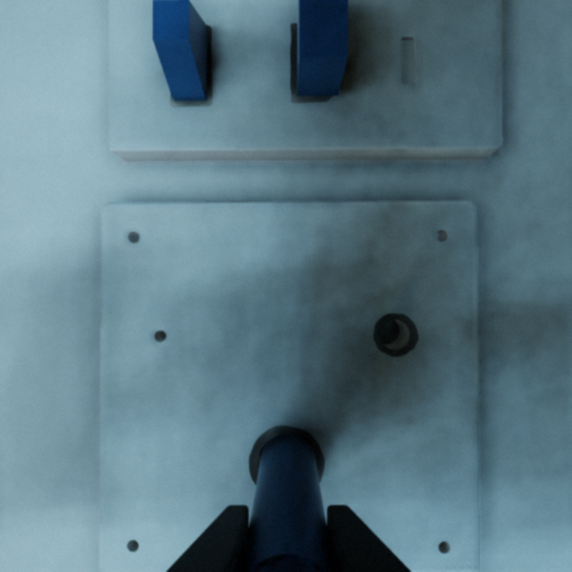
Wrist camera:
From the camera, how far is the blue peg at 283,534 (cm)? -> 5.6 centimetres
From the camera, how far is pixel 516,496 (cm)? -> 10.4 centimetres
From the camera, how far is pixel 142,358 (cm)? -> 9.7 centimetres
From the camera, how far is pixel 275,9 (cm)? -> 9.8 centimetres
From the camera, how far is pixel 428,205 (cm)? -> 9.7 centimetres
